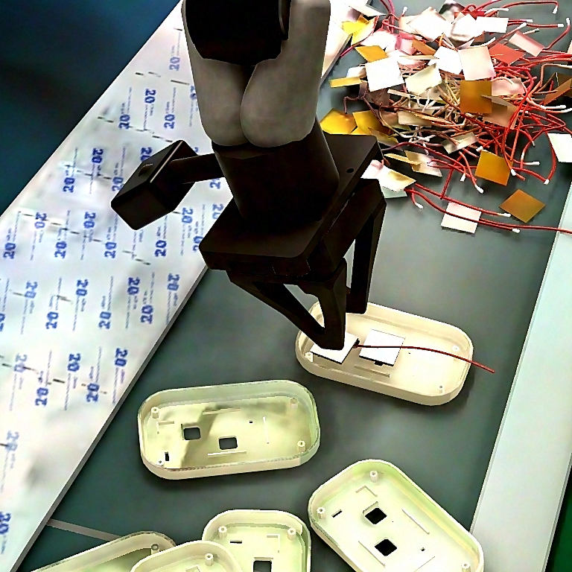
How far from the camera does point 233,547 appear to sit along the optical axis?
91.4cm

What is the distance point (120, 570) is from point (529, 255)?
0.325 metres

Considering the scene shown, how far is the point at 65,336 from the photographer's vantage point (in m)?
1.004

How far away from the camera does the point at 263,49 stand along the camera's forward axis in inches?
34.49

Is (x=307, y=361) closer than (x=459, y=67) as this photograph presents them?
Yes

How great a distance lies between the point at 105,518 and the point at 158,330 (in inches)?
5.04

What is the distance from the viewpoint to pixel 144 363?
0.994 meters

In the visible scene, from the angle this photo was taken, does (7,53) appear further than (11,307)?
Yes

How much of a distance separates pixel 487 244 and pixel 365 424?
16.0 cm

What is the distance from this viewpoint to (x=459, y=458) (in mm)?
957

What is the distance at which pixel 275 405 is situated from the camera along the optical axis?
978 mm

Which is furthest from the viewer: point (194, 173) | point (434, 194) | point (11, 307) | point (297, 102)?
point (434, 194)

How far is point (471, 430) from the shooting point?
970 mm

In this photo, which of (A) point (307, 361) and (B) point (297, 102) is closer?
(B) point (297, 102)

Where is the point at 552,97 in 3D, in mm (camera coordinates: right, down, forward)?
(173, -122, 1140)

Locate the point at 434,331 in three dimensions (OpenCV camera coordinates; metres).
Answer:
(0.086, 0.026, 1.013)

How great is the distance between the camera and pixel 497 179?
1089 mm

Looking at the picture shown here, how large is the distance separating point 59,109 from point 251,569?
0.379m

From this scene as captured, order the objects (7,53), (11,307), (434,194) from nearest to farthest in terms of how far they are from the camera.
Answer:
1. (11,307)
2. (434,194)
3. (7,53)

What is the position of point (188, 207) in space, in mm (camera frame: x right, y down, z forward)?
(-60, -48, 1076)

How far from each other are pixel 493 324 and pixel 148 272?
0.673 ft

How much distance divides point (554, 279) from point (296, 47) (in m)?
0.248

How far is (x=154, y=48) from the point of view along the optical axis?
3.865 ft
